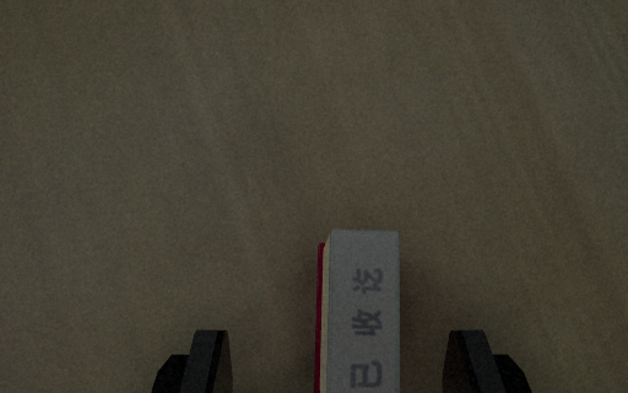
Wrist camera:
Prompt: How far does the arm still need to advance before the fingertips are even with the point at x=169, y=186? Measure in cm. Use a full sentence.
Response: The remaining forward travel before the fingers are even with the point at x=169, y=186 is 5.9 centimeters.

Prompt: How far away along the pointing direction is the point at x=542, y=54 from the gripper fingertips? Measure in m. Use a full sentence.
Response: Projected onto the approach axis, the distance from the fingertips to the point at x=542, y=54 comes to 0.088 meters.

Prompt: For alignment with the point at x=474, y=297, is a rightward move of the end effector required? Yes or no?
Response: Yes.

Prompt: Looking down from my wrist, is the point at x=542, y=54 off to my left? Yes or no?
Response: No.

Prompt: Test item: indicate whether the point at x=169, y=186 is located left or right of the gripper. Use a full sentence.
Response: Compared with the jaws, the point at x=169, y=186 is off to the left.

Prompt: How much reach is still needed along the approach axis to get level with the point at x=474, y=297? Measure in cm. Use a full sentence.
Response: The approach-axis offset between the TCP and the point at x=474, y=297 is 3.6 centimeters.

